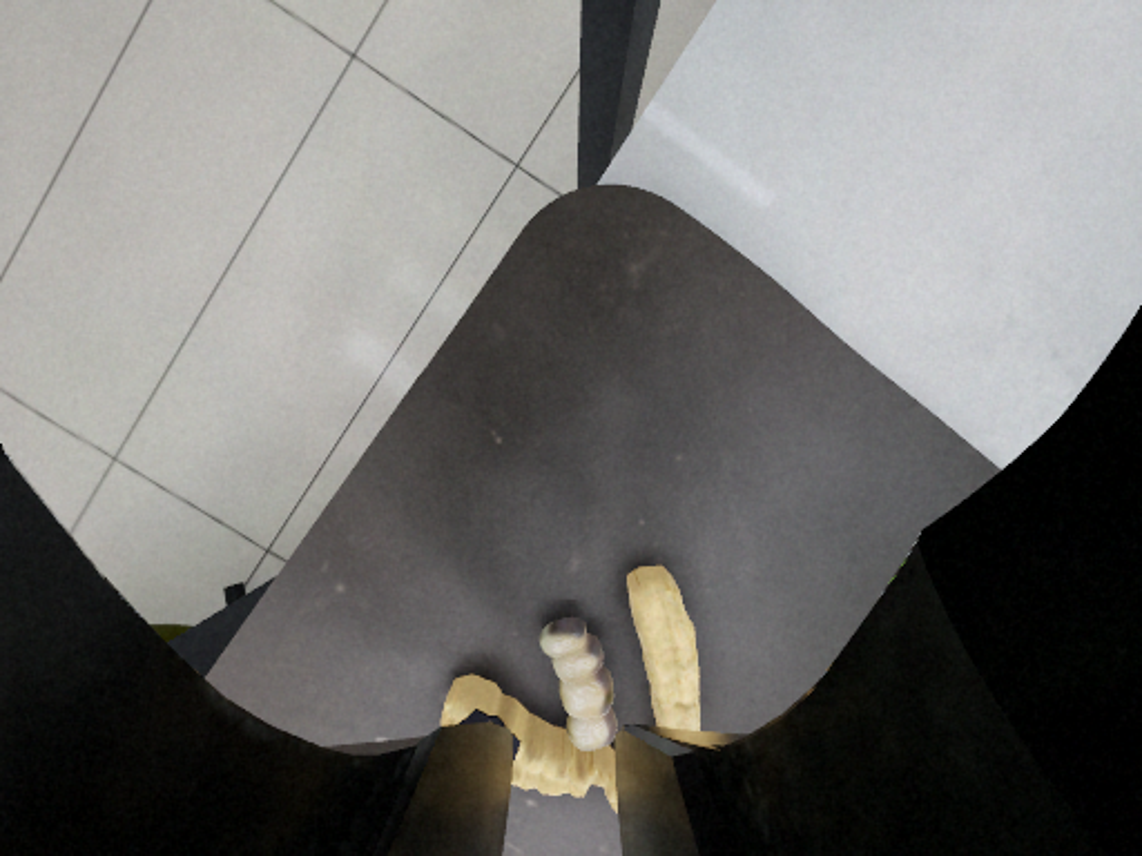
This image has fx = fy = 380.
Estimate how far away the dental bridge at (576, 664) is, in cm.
9.6
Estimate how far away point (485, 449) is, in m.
0.100
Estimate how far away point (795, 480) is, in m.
0.101
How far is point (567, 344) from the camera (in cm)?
9.8
